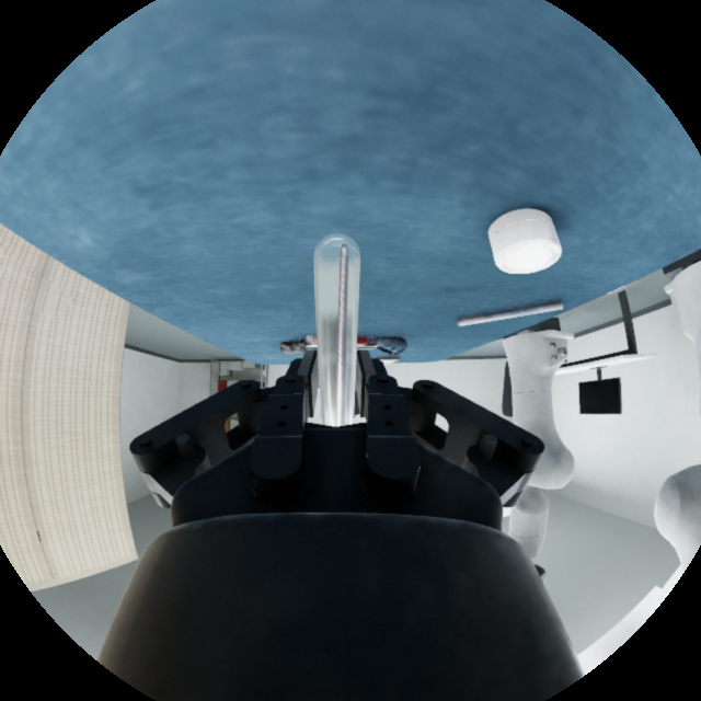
### the clear tube at (332, 303) or the white round lid at (508, 237) nearer to camera
Use a full sentence.
Of the clear tube at (332, 303) and the white round lid at (508, 237), the shallower in depth is the clear tube.

### How much farther from the viewer is pixel (398, 302) than pixel (283, 93)? Use a full sentence.
Behind pixel (283, 93), at a greater camera distance, sits pixel (398, 302), by 30.1 centimetres.

### depth of pixel (195, 228)
Use a full sentence.
From the viewpoint of this photo, pixel (195, 228) is 18.5 centimetres away.

### From where this photo was taken, how far away is pixel (543, 218)? Use a full sentence.
Pixel (543, 218) lies at roughly 15.6 centimetres from the camera.

### Depth to pixel (219, 500), please. Use a full sentence.
Looking through the camera, pixel (219, 500) is about 5.2 centimetres away.

### Could you check which is nearer to the camera, pixel (502, 481) or pixel (152, 267)? Use a full sentence.
Comparing how far pixel (502, 481) and pixel (152, 267) are from the camera, the nearer is pixel (502, 481).

### Estimate the distance that separates the clear tube at (332, 303) and pixel (398, 302). Use a full sentence.
The real-world distance between the clear tube at (332, 303) and pixel (398, 302) is approximately 27.9 centimetres.

